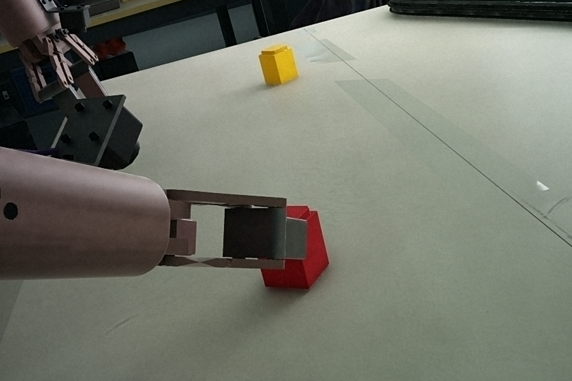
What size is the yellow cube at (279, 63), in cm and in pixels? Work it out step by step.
True span ~ 4.5 cm
Edge pixels: (261, 68), (294, 60)
Apparent span = sqrt((294 - 261)**2 + (68 - 60)**2) = 34 px
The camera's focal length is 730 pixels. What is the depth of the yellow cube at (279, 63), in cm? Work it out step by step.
Distance = focal length * true span / apparent span = 730 * 4.5 / 34 = 96.6 cm
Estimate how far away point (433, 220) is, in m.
0.497
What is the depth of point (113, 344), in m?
0.443
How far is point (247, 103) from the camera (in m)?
0.888
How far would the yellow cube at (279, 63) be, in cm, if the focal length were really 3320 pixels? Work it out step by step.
Distance = focal length * true span / apparent span = 3320 * 4.5 / 34 = 439.4 cm
